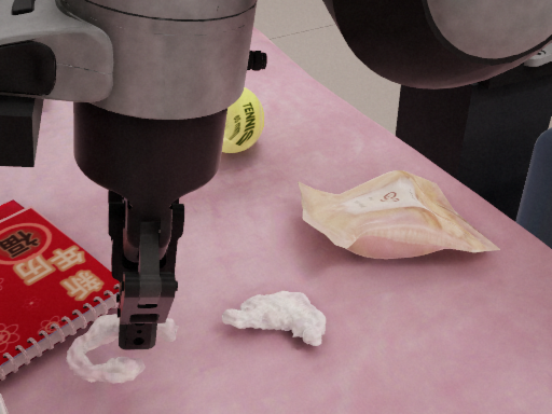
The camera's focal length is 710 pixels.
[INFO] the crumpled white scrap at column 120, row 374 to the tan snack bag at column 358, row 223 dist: 216 mm.
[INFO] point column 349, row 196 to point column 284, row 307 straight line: 133 mm.
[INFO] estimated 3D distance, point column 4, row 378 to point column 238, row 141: 308 mm.
